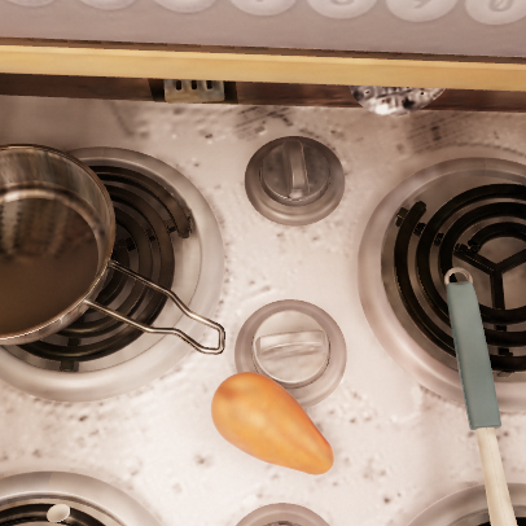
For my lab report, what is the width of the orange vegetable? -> 1.2 inches, roughly.
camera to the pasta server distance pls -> Approximately 14.2 inches.
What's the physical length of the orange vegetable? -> Maybe 2.4 inches.
